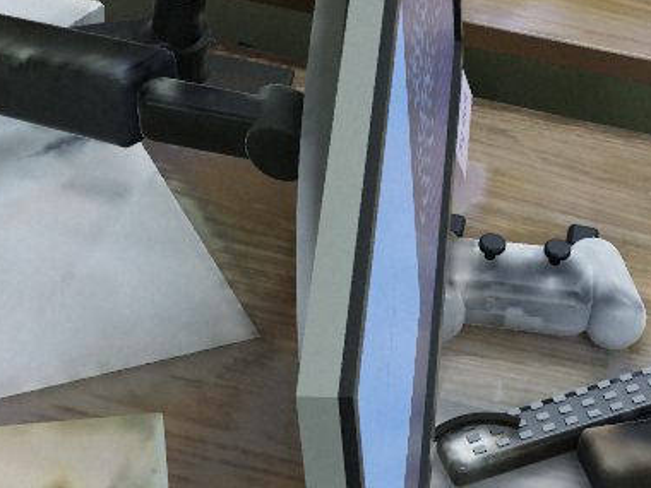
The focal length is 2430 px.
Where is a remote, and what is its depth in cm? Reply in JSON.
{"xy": [483, 444], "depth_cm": 153.4}
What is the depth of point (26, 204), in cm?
170.9
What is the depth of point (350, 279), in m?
1.057
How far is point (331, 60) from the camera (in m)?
1.195
